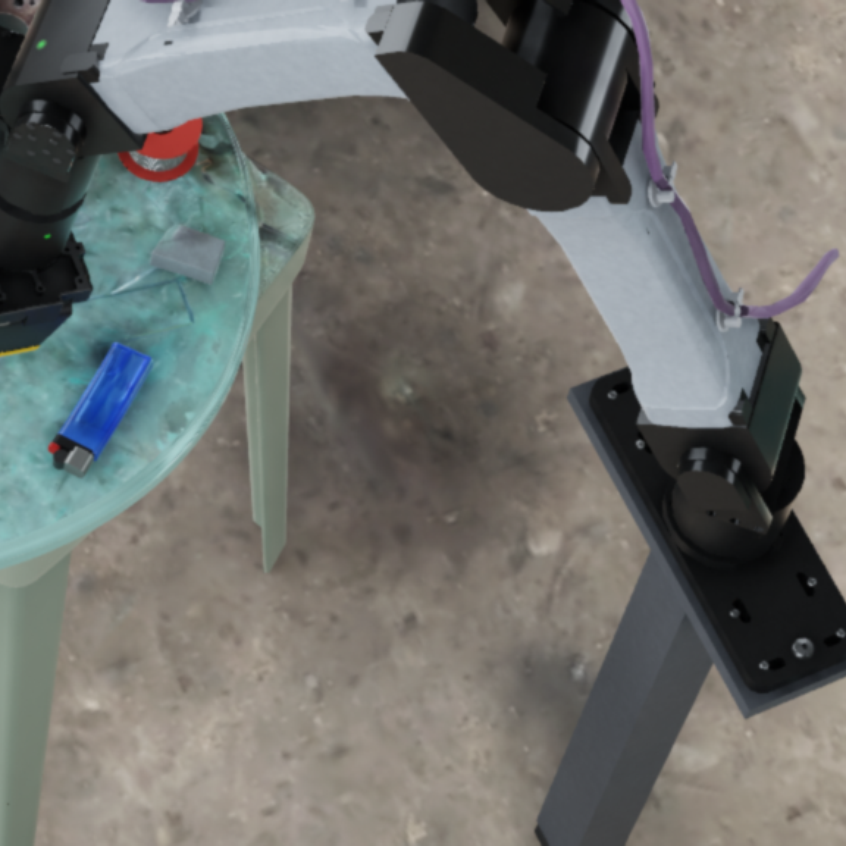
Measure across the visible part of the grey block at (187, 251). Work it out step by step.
Physical span: about 3.6 cm
Endpoints: (158, 242), (220, 263)
Span in the image = sqrt((220 - 158)^2 + (263 - 242)^2) = 65 px
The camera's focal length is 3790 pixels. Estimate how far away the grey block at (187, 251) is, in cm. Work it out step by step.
Distance from the camera = focal length * physical span / span in the image = 3790 * 3.6 / 65 = 209.9 cm
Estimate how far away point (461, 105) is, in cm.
171.3
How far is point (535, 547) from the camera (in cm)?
258.0
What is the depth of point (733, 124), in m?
2.77
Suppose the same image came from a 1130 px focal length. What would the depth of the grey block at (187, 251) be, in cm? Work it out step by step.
Distance from the camera = focal length * physical span / span in the image = 1130 * 3.6 / 65 = 62.6 cm
